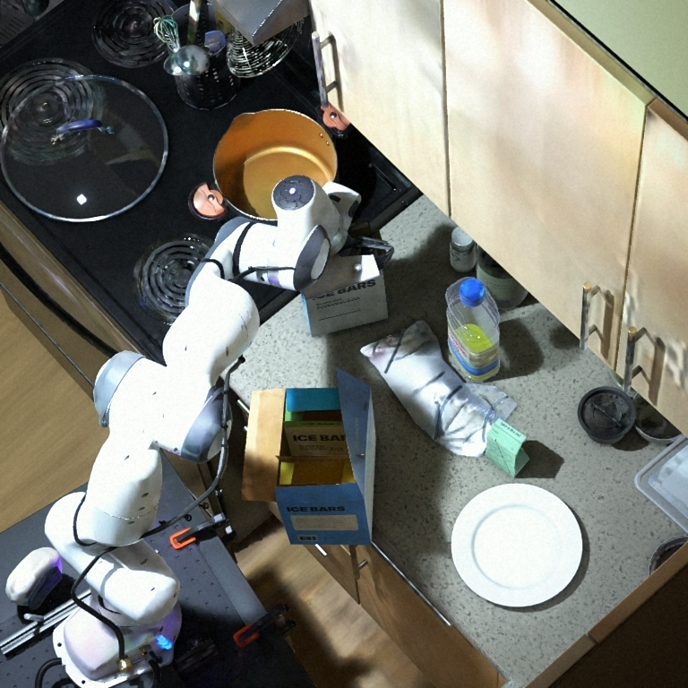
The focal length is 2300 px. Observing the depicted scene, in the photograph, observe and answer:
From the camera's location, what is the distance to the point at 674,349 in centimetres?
318.8

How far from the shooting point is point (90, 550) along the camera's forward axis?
3621 mm

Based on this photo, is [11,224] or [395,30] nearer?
[395,30]

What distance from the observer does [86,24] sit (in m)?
4.386

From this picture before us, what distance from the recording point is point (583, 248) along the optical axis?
320.2 cm

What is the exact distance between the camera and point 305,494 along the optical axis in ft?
12.333

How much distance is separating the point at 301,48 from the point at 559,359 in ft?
2.374

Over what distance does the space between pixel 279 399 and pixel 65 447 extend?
1.269 m

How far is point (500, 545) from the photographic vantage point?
12.943ft

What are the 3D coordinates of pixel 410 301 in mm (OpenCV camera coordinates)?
(120, -77, 4153)

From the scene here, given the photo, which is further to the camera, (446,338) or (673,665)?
(446,338)

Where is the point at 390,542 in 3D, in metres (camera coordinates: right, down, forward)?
(0.079, 0.342, 3.966)

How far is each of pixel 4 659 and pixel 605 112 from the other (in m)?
1.692

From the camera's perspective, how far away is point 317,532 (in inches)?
153.91

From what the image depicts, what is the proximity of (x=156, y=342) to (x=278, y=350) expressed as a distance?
21.8cm

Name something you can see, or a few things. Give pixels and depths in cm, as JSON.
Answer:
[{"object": "white plate", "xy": [541, 539], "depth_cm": 394.5}, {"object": "plastic bottle", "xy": [471, 340], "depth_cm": 392.8}, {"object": "small green carton", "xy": [511, 452], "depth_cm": 390.5}, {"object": "dark grey container", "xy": [609, 408], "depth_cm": 399.3}, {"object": "glass pan lid", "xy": [86, 174], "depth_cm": 420.3}, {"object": "blue ice bar box", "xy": [342, 514], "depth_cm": 383.2}]

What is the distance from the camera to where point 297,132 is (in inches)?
164.62

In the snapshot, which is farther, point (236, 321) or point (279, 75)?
point (279, 75)
